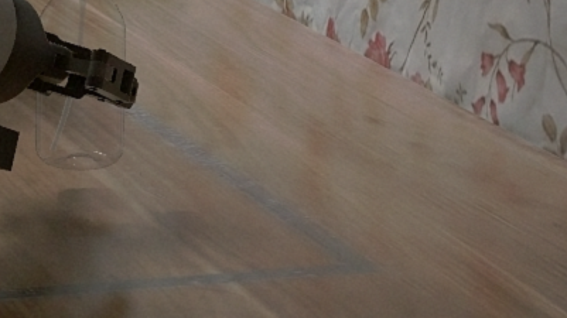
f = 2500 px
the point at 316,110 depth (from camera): 1.99m
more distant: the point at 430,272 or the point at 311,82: the point at 311,82
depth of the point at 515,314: 1.49m
